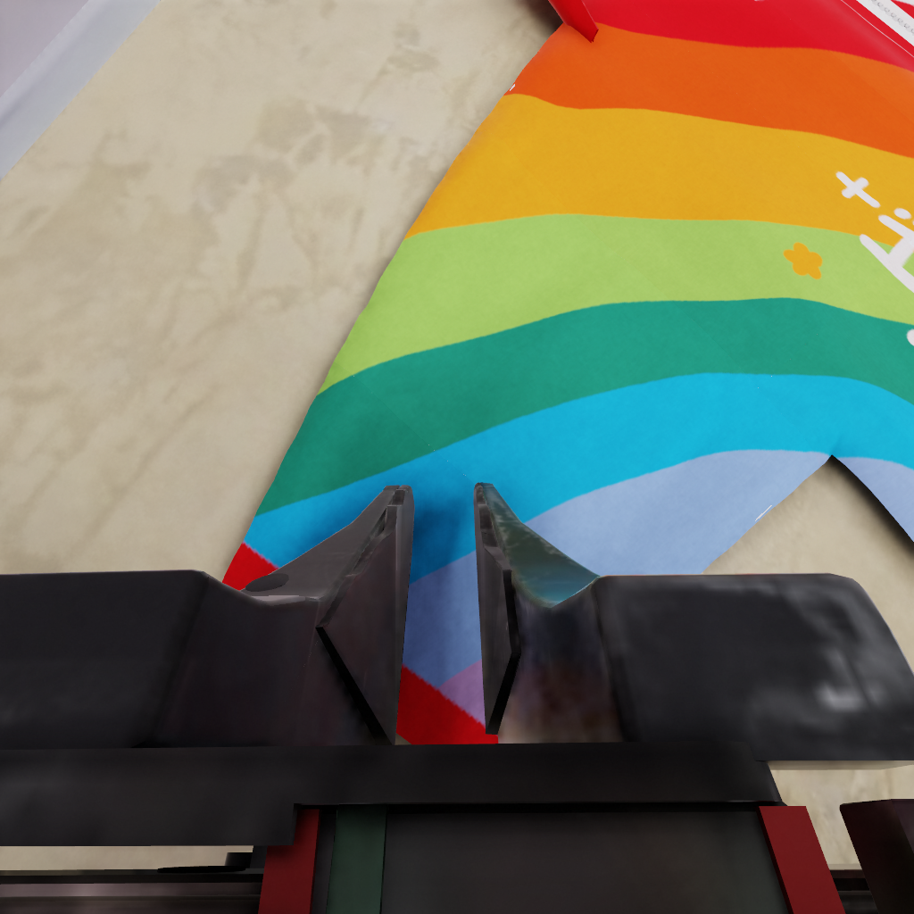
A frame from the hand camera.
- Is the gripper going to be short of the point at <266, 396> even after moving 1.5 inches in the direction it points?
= yes
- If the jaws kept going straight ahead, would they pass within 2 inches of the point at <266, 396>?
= no
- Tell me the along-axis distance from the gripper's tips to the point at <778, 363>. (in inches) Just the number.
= 2.1
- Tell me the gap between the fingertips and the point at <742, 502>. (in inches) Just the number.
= 4.4
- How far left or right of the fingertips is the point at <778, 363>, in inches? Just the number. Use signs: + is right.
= +4.9
